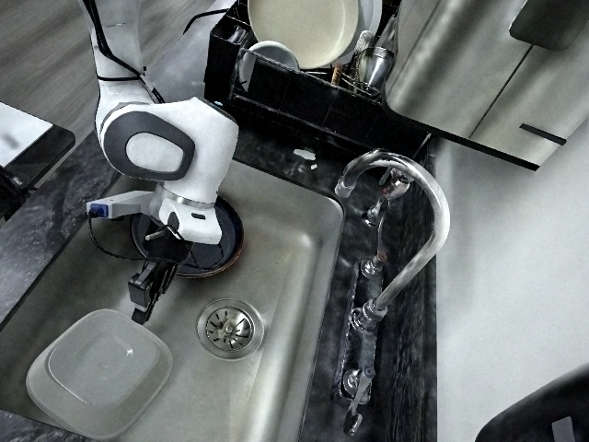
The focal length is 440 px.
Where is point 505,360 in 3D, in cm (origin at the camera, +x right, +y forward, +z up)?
(21.5, 45.3, -14.2)

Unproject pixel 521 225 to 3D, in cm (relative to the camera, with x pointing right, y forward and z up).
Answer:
(26.3, 51.5, -0.5)

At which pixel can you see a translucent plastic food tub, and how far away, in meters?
[81, 380], 0.609 meters

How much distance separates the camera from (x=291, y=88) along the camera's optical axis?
2.749ft

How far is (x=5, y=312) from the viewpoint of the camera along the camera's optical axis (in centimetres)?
55.5

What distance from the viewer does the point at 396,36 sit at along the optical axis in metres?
0.549

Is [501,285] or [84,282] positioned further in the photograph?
[84,282]

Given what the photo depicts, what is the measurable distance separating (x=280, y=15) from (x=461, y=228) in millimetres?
557

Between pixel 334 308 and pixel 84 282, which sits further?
pixel 84 282

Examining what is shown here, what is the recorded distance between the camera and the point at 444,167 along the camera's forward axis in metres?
0.821

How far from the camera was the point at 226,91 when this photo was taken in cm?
90.9

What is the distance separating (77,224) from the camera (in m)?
0.663

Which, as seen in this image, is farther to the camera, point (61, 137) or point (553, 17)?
point (61, 137)

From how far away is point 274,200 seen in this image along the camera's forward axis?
922 mm

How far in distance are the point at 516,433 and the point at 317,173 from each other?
27.53 inches

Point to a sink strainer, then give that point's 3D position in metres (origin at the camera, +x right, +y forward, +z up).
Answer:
[221, 326], at (-0.134, 0.816, -0.194)

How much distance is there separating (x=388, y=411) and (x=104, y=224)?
22.18 inches

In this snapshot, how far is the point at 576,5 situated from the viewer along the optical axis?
38.7 cm

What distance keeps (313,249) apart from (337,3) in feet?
1.671
